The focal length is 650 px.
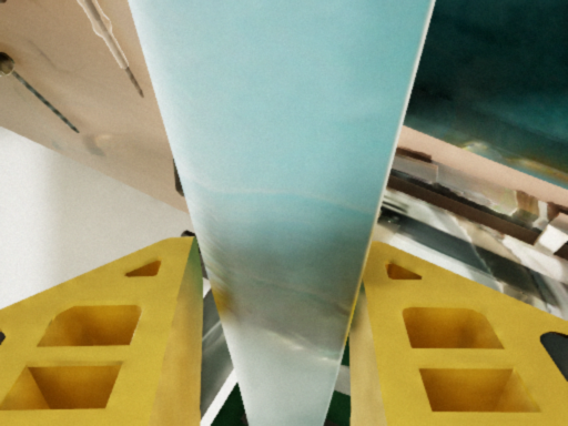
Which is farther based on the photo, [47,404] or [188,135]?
[47,404]

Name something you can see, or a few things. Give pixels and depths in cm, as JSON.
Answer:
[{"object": "clear screwdriver", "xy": [103, 31], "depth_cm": 32.0}, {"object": "small screwdriver", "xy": [4, 64], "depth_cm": 40.1}]

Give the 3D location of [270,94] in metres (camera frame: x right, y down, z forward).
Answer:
(-0.001, -0.009, 0.048)

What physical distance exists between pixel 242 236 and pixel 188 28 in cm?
3.1

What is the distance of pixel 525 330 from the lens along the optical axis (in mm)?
77

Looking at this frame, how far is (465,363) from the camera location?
0.071 meters

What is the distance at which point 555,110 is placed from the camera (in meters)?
0.223

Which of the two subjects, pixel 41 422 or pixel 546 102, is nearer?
pixel 41 422

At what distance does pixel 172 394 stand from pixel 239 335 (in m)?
0.027

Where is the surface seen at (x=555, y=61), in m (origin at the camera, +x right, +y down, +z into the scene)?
(0.086, -0.048, 0.206)

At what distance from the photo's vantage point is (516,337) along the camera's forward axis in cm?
7.6

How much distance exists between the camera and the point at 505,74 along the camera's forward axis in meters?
0.220

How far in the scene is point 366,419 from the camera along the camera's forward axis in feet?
0.263

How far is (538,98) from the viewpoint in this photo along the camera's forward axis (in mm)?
222

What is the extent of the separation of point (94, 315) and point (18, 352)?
1.3 centimetres

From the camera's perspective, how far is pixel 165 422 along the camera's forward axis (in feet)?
0.234

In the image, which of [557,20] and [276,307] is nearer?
[276,307]
